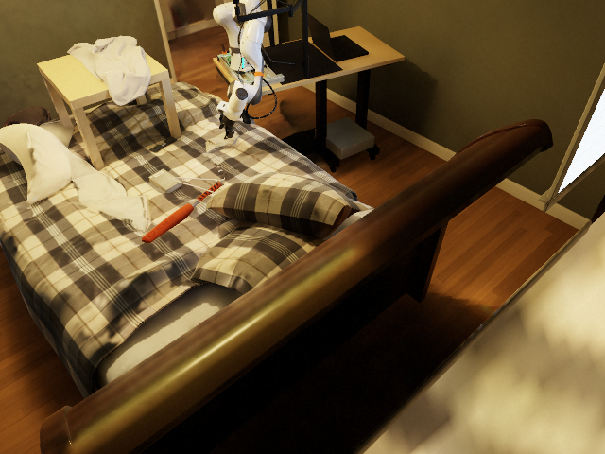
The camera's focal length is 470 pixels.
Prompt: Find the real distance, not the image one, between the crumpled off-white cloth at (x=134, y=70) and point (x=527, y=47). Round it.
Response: 2.3 m.

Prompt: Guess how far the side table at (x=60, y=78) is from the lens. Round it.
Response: 2.6 m.

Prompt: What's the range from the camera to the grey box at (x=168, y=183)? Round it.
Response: 2.5 m.

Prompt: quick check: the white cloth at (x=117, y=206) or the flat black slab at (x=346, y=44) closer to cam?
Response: The white cloth.

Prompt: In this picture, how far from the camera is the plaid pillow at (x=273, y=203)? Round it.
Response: 2.1 m.

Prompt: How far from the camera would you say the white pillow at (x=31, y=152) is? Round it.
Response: 2.4 m.

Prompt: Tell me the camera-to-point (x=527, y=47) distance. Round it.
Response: 2.8 m.

